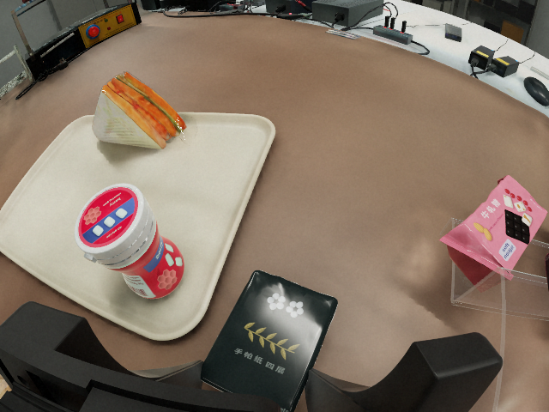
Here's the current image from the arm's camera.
Estimate the distance that separates the red gum bottle at (147, 277) and the computer mouse at (542, 94). (Unit: centimetres) -> approx. 74.2 cm
I'd like the distance from the camera to the machine at (38, 63). (Unit: centimetres) -> approx. 66.6 cm
distance from camera to the surface at (502, 239), in centimetres? -> approx. 14.0 cm
Please give distance of the pink pack at (485, 231) from the machine at (38, 63). (Unit: centimetres) -> approx. 124.1 cm
Who's farther from the camera here, the computer mouse at (542, 94) or the pink pack at (485, 231)? -> the computer mouse
How far away does the red gum bottle at (147, 277) sit from the point where this was shot, in centimetres? -> approx. 18.2 cm
For this image, is the black pack at (265, 364) less than 30 cm away from the camera? Yes or no? -> yes
